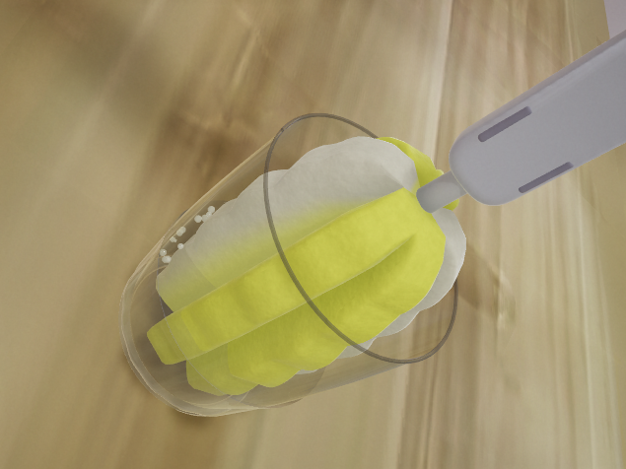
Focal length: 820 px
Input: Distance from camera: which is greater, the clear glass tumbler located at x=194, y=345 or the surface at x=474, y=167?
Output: The clear glass tumbler located at x=194, y=345 sits farther back.
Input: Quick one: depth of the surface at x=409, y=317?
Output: About 0.223 m.
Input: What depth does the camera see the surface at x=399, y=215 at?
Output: 0.198 m or so.
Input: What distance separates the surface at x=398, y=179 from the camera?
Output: The surface at x=398, y=179 sits about 0.203 m away.
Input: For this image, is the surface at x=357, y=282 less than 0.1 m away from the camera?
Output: No.
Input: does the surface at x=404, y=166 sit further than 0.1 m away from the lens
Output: Yes.
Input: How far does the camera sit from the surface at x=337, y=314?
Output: The camera is 0.208 m from the surface at x=337, y=314.
